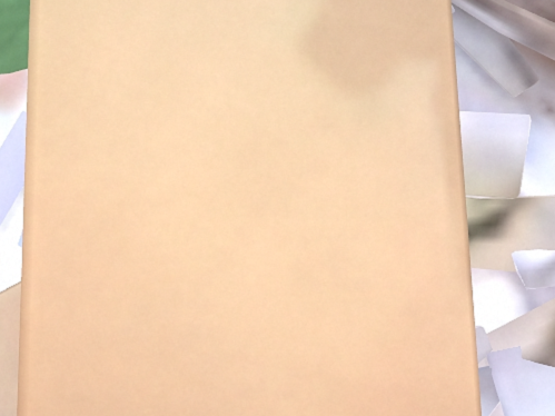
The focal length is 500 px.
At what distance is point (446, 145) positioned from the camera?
0.273 ft

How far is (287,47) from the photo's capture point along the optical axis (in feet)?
0.273

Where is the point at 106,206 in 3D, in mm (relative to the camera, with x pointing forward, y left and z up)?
(79, 27, 0)

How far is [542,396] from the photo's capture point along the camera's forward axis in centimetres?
12.2

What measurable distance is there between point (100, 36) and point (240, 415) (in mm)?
65

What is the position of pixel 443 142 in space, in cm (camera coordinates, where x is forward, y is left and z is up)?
(8.3, -2.7, 1.1)

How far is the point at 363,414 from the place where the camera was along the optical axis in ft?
0.258

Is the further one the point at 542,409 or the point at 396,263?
the point at 542,409

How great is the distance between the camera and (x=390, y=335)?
0.263ft

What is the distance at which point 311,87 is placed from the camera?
3.26 inches

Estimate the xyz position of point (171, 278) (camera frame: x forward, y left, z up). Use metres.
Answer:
(0.079, 0.017, -0.011)

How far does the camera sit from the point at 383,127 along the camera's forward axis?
0.272 ft

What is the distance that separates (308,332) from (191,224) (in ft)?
0.082

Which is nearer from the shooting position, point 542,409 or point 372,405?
point 372,405

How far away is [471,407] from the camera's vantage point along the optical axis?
0.080 metres

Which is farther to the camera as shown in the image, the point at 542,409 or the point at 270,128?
the point at 542,409

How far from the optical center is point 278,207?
8.1 cm

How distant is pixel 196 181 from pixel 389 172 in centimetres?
3.1

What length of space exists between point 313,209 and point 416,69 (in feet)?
0.096

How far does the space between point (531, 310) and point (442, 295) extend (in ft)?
0.210

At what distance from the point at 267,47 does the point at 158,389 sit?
0.057 meters
